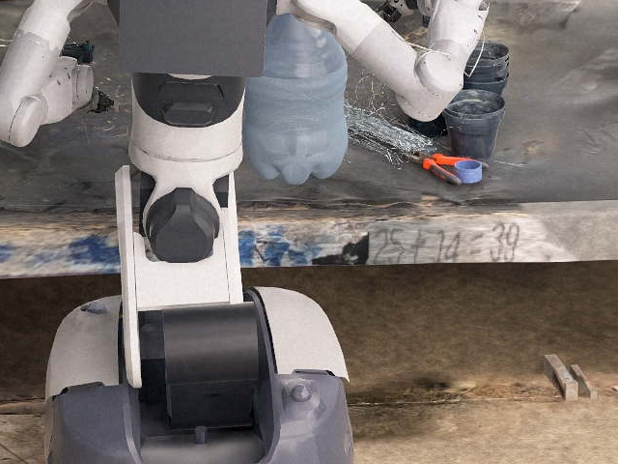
Operator: If I'm looking through this camera, how far away is the spot at pixel (x=20, y=93), in cm? Roughly is fine.
Robot: 350 cm
Operator: Estimate the distance that separates the orange pliers at (x=447, y=177) and the spot at pixel (x=62, y=331). Measure in cm. Roughly is fine.
Robot: 94 cm
Operator: The orange pliers at (x=447, y=177) — depth, in cm? Roughly is fine.
Robot: 416 cm
Operator: Camera distance of the spot at pixel (x=186, y=266), in cm? Roughly is fine.
Robot: 364 cm
Operator: How far is the spot at pixel (x=62, y=331) from where the picture was taken, in cm? Roughly is fine.
Robot: 388 cm
Operator: How much distance separates the camera from the spot at pixel (x=154, y=141), in cm? Roughly is fine.
Robot: 365 cm
